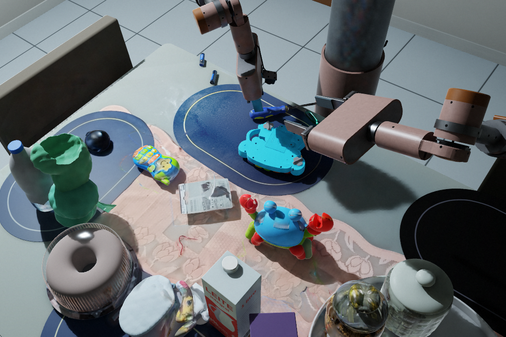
(1) Say the depth of the blue toy crab. No need to be exact.
Solution: 95 centimeters
(2) Let's figure out how wide the cake container at x=79, y=257 is. No need to be exact.
Solution: 17 centimeters
